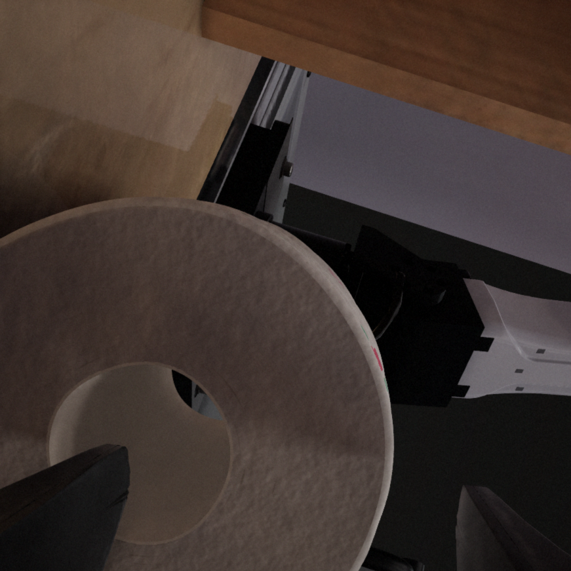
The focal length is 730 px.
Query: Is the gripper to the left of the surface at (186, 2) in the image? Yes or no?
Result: no
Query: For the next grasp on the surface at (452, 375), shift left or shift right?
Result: right
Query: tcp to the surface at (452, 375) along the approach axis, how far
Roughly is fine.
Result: ~21 cm
